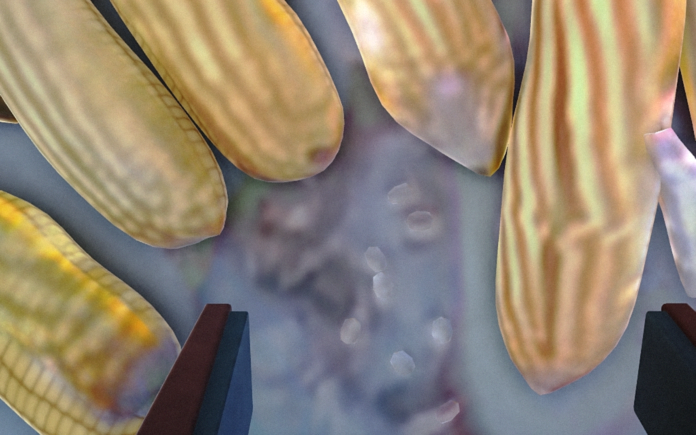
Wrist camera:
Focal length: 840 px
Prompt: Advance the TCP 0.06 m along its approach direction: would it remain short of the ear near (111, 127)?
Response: Yep

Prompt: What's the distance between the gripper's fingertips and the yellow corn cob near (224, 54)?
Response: Around 14.1 cm, I'd say.

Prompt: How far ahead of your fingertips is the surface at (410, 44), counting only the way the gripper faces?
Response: 12.6 cm more.

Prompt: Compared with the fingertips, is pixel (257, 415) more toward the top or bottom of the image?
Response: Pixel (257, 415) is nearer the bottom of the image than the fingertips.

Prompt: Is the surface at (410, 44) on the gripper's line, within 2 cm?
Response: Nope

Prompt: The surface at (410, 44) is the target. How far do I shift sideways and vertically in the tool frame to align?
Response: It's 0.3 cm right and 3.4 cm up in the gripper's frame.

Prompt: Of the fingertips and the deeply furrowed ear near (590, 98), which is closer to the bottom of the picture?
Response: The fingertips are nearer the bottom of the picture than the deeply furrowed ear near (590, 98).

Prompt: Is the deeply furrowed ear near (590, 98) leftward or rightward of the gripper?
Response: For the deeply furrowed ear near (590, 98), it's right.

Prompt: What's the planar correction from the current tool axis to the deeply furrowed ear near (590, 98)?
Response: Shift 5.5 cm right and 2.0 cm up.

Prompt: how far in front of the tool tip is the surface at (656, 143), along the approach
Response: The surface at (656, 143) is 10.3 cm ahead.

